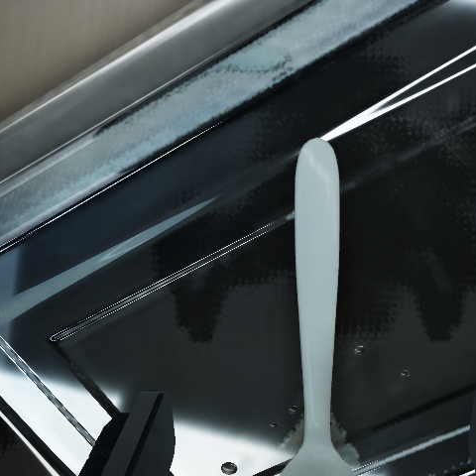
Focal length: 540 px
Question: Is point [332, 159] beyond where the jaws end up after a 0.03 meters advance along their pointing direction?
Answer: no

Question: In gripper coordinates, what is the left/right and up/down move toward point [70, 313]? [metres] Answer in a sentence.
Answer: Go 0.07 meters left and 0.02 meters up.

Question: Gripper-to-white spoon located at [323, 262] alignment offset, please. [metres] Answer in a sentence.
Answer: Slide 0.00 meters right and 0.04 meters up.

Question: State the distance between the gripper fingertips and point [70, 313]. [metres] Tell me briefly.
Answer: My estimate: 0.08 meters.

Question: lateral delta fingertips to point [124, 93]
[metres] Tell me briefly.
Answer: Estimate: 0.05 meters left.

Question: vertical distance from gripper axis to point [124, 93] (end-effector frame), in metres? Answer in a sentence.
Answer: Move 0.08 meters up.

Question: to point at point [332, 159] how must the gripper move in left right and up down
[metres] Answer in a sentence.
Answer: You'd go 0.00 meters right and 0.07 meters up.

